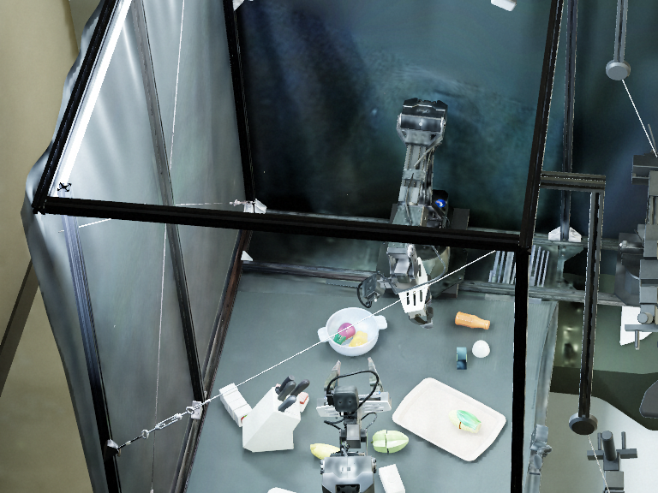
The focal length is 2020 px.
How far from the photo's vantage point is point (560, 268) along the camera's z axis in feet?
15.450

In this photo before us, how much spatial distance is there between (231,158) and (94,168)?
1.136m

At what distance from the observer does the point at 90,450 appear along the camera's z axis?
361.3 cm

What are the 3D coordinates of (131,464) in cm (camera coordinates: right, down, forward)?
(-38.3, 42.3, 392.8)

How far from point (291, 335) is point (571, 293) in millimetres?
647

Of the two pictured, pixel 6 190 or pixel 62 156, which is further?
pixel 6 190

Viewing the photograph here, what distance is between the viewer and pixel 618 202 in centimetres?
472.9

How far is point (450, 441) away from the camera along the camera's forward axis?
4385 mm

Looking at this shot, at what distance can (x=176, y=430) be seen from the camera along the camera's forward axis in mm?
4308

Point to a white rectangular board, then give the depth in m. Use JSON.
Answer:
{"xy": [418, 415], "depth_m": 4.437}

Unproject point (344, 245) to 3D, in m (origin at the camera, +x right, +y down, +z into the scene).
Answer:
(0.038, -0.003, 4.800)

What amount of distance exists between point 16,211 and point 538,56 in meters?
1.797

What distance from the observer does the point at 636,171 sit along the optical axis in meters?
4.381

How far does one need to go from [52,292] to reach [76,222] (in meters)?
0.148

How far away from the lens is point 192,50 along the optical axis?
4154 mm

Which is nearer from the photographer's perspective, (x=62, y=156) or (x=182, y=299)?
(x=62, y=156)

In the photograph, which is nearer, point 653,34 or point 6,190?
point 653,34

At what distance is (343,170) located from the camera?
15.589ft
